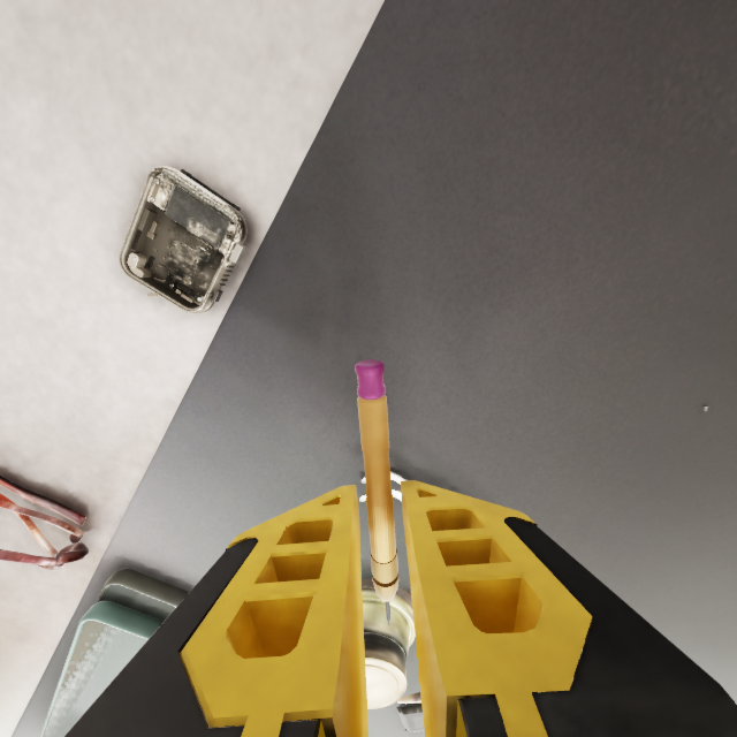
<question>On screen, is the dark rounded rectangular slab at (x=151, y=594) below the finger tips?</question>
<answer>yes</answer>
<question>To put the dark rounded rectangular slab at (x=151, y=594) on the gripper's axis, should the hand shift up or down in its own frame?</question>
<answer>down</answer>
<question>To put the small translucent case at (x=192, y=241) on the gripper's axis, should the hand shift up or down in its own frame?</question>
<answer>up</answer>
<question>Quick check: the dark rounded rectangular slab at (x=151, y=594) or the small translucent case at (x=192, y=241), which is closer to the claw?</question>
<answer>small translucent case</answer>
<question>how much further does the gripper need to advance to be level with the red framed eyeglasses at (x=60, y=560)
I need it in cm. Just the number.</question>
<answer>2.8</answer>
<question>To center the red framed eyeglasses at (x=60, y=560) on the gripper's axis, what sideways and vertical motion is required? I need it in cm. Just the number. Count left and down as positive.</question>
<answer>+15.1, +6.7</answer>
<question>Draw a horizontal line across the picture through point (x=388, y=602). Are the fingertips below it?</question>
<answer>no</answer>
